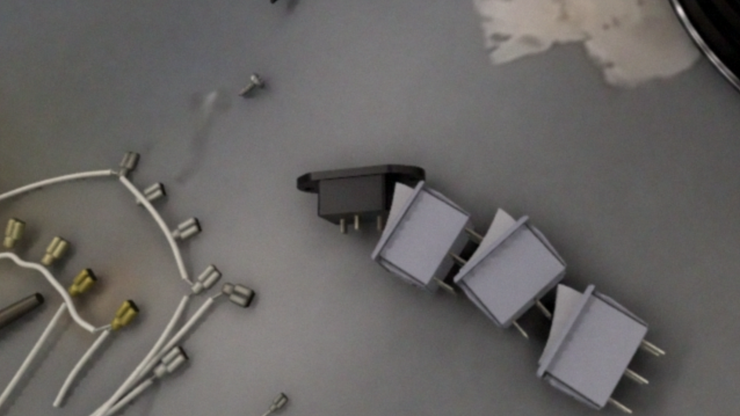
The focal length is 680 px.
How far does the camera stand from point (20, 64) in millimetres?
345

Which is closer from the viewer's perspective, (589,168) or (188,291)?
(589,168)

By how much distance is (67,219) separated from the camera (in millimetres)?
302

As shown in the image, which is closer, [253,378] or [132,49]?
[253,378]

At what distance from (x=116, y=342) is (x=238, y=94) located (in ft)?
0.36

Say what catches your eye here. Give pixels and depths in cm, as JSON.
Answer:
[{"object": "white wire harness", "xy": [210, 271], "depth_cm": 26.7}, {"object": "white wires", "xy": [89, 278], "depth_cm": 27.9}, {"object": "grey rocker switch", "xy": [516, 256], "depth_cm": 20.8}]

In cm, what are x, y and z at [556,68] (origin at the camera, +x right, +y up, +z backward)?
(7.0, 5.2, -24.8)

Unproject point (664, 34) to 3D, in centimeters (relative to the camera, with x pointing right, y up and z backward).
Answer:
(10.8, 6.4, -23.8)

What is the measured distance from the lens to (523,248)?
0.21m

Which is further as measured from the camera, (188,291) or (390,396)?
(188,291)

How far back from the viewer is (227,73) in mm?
300

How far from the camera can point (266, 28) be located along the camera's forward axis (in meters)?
0.30

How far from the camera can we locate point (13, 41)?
0.35m

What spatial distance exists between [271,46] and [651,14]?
0.514 feet

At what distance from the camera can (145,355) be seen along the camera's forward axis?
26.7cm

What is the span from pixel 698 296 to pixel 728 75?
77mm

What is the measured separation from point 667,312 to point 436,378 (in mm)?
77

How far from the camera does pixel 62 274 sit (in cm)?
29.3
